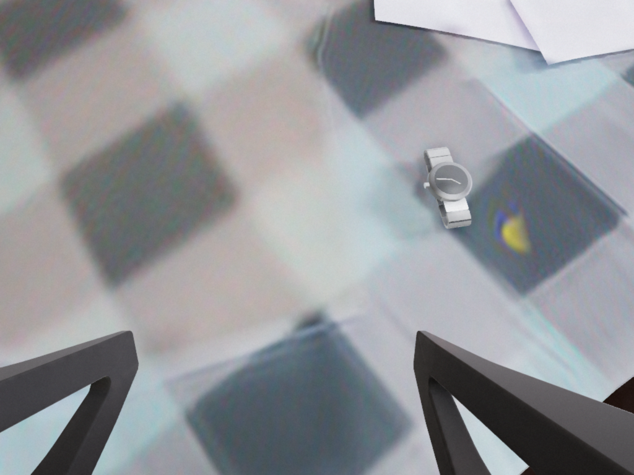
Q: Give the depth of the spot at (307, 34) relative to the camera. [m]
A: 0.325 m
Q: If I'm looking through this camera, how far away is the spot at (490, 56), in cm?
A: 31.5 cm
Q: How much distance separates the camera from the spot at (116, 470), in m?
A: 0.215 m
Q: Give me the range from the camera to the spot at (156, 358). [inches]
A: 9.3 in
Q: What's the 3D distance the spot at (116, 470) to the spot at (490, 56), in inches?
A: 16.5 in
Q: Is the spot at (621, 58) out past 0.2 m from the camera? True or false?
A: true
